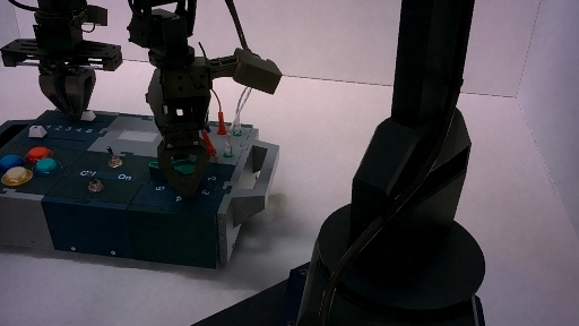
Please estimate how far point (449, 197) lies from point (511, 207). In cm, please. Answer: approximately 42.2 cm
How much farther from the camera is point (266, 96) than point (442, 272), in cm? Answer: approximately 66.1 cm
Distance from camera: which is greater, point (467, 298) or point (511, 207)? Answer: point (511, 207)
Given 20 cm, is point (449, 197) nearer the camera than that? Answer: no
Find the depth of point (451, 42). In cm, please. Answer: approximately 30.3 cm
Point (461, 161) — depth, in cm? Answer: approximately 37.2 cm
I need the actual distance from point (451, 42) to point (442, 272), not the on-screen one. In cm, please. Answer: approximately 16.0 cm
